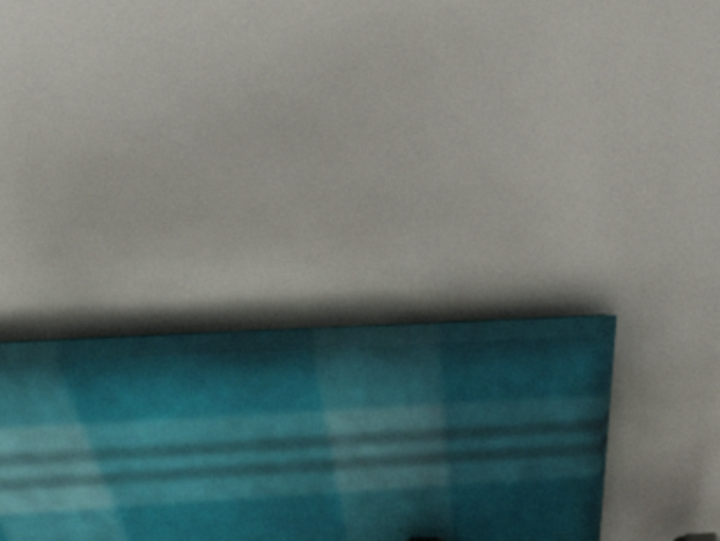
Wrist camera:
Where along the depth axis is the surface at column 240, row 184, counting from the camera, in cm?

8.7

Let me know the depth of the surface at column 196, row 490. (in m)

0.105

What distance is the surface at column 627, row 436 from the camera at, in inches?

4.0

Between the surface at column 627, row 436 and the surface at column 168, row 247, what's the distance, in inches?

2.4

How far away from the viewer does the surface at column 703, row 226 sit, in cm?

8.4

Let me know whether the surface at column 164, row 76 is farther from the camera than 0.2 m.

no

